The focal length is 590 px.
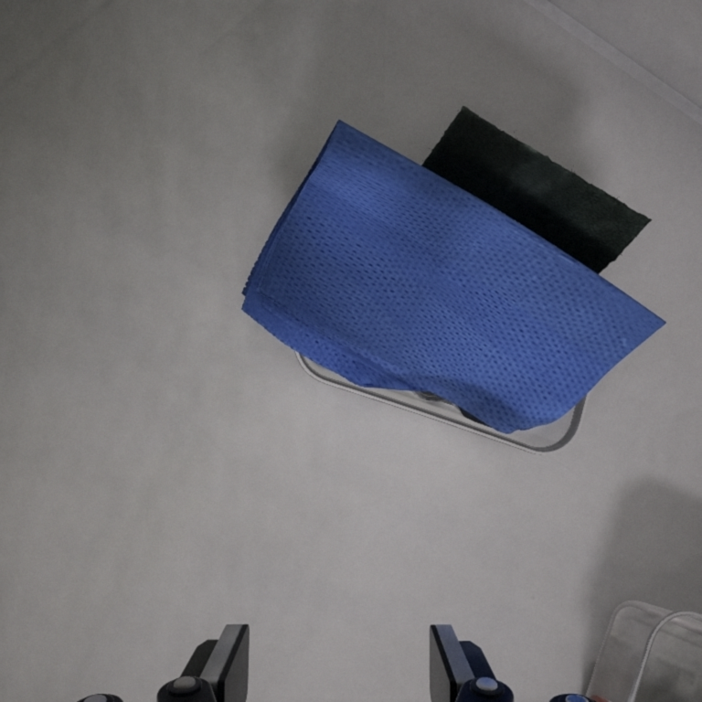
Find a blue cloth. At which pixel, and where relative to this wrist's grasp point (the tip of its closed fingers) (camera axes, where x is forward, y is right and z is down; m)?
(373, 280), offset (0.140, 0.016, -0.130)

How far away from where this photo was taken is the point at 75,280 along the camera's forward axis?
34.7 cm

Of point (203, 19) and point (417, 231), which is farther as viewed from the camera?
point (203, 19)

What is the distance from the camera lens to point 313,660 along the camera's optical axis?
13.76 inches

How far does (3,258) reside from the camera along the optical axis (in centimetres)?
34.1

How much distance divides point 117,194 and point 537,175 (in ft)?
0.792

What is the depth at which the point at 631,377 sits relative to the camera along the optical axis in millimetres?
402

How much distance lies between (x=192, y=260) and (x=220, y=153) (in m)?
0.071

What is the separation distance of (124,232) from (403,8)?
23.8 cm

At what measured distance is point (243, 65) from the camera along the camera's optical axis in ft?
1.234

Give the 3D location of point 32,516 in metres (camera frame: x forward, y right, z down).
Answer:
(0.331, -0.178, 0.093)

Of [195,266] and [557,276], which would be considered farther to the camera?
[195,266]

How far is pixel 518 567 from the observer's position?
37.6cm

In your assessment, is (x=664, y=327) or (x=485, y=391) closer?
(x=485, y=391)

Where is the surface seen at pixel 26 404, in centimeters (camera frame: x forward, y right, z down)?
(33.6, -18.4, 3.0)

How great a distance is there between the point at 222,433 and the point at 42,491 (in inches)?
4.06

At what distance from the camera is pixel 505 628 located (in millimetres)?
371

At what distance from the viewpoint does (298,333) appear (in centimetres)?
30.5
